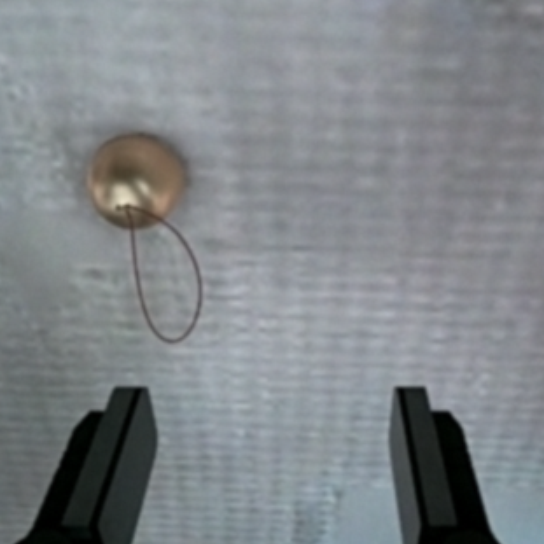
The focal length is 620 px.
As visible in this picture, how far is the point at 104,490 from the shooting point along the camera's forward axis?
0.385 feet

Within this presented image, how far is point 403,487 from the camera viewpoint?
0.127 m

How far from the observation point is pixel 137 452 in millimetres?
135

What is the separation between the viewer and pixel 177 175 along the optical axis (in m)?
0.205

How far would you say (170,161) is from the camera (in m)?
0.203

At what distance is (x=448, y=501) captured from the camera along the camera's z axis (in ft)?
0.364

